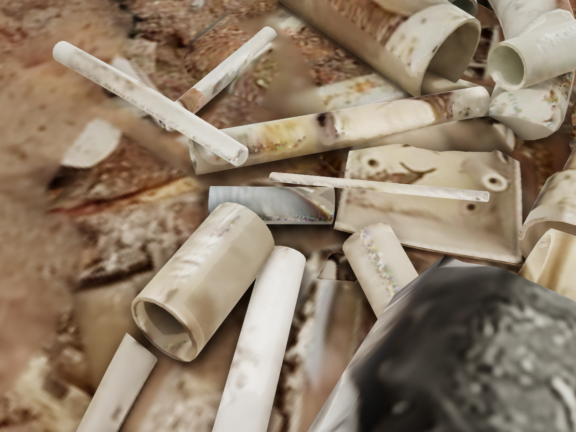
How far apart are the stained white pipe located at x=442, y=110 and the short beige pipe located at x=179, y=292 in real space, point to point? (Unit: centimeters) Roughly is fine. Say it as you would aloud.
Eighteen centimetres

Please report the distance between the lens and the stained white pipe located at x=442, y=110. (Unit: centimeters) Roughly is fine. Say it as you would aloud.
Thirty-two centimetres

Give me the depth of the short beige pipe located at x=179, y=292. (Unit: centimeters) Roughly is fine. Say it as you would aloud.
Twenty-two centimetres

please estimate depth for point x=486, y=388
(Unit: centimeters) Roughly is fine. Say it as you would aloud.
Fourteen centimetres

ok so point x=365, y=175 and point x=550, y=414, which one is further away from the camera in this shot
Point x=365, y=175

